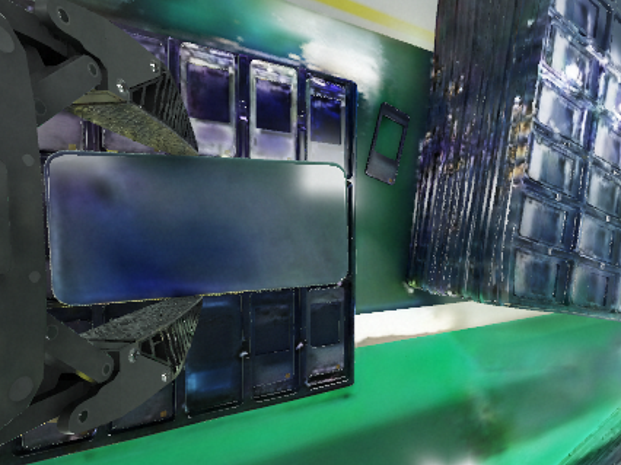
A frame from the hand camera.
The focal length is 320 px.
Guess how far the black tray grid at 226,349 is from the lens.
Approximately 35.1 cm.
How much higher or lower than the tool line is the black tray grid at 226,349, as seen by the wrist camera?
Roughly 13.2 cm down.
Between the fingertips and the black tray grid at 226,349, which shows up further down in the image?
In the image, the black tray grid at 226,349 appears further down.
